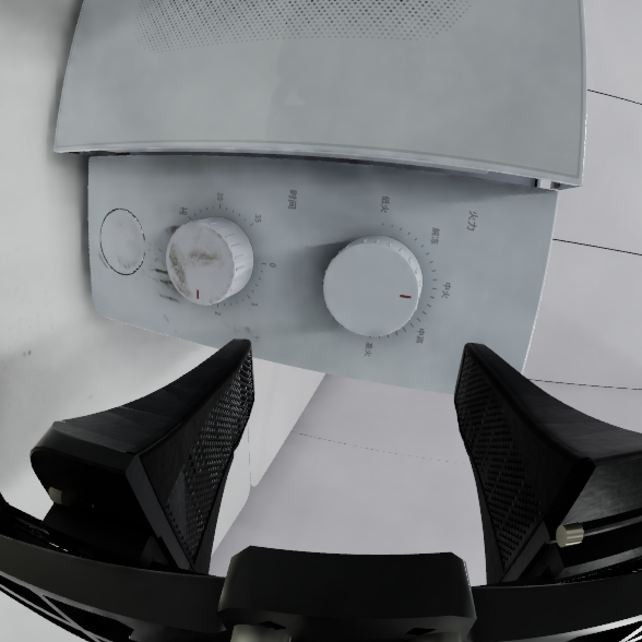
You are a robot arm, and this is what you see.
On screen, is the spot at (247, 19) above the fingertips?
Yes.

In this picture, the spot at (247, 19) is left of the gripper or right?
For alignment with the spot at (247, 19), the direction of travel is left.

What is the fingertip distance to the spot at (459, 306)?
The gap between the jaw tips and the spot at (459, 306) is about 6.1 cm.

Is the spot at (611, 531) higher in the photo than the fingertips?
No.

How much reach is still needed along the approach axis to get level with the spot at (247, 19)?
Looking down the gripper's axis, the fingertips are behind the spot at (247, 19) by 5.3 cm.

